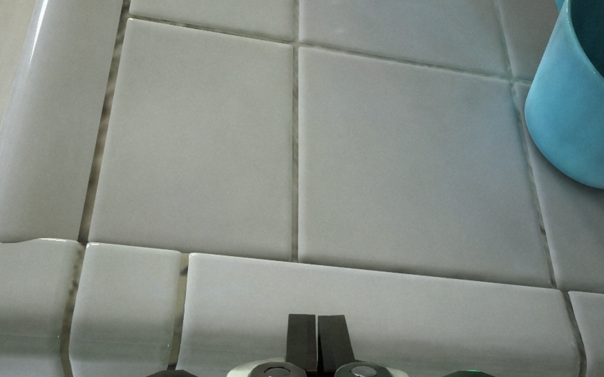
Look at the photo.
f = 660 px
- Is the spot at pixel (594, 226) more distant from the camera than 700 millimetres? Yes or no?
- No
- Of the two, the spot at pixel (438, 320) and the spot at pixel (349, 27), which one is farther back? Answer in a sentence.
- Of the spot at pixel (438, 320) and the spot at pixel (349, 27), the more distant from the viewpoint is the spot at pixel (349, 27).
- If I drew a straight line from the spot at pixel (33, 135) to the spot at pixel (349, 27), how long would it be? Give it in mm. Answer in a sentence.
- The segment joining the spot at pixel (33, 135) and the spot at pixel (349, 27) has a length of 156 millimetres.
